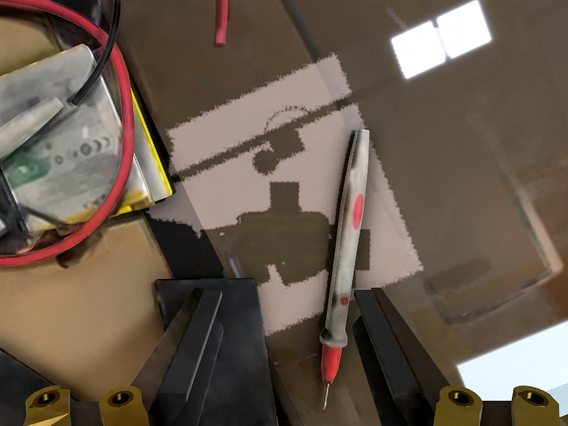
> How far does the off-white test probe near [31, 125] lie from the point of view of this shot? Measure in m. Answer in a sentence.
From the viewpoint of this photo, the off-white test probe near [31, 125] is 0.176 m away.
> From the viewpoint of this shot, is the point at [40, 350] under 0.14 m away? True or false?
False.
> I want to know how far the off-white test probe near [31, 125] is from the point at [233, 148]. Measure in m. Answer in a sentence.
The Euclidean distance from the off-white test probe near [31, 125] to the point at [233, 148] measures 0.087 m.
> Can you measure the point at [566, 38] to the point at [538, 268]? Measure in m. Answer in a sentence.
The distance of the point at [566, 38] from the point at [538, 268] is about 0.111 m.
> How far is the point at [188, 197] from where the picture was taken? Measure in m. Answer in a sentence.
The estimated depth of the point at [188, 197] from the camera is 0.203 m.
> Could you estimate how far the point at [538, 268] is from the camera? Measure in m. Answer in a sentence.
From the lens, the point at [538, 268] is about 0.209 m away.
